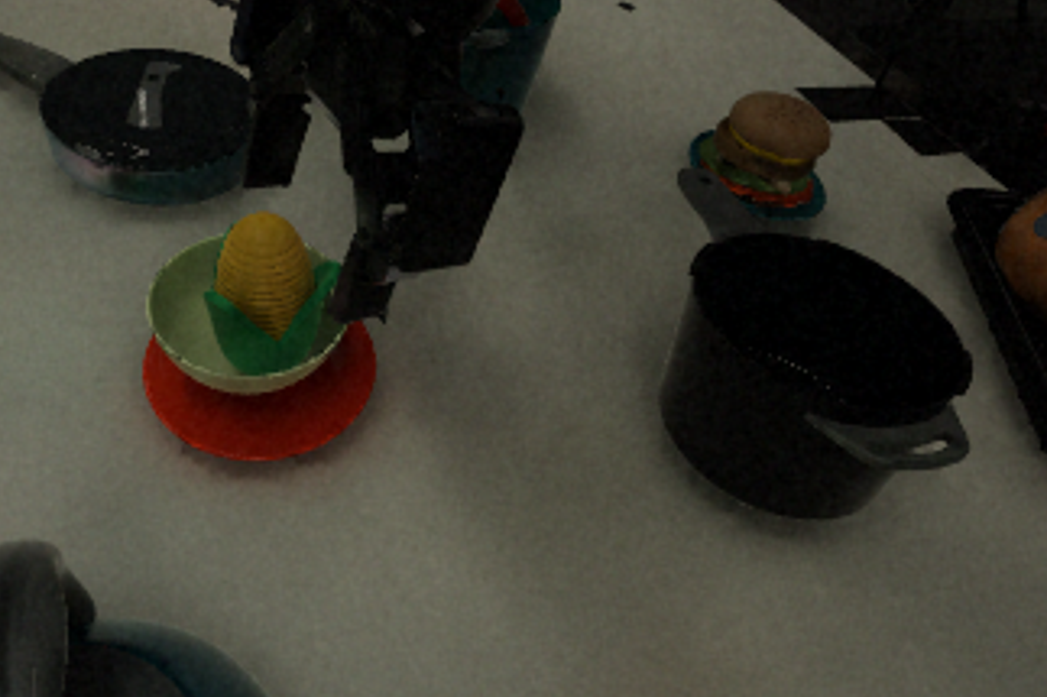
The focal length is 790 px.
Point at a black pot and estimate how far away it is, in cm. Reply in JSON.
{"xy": [776, 403], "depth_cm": 30.4}
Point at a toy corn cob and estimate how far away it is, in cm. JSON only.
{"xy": [277, 332], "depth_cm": 31.8}
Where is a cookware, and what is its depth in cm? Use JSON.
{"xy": [160, 131], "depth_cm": 40.6}
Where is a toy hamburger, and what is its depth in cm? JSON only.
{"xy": [756, 137], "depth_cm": 49.7}
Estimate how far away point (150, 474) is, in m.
0.311
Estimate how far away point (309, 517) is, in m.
0.312
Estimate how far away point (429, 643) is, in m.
0.288
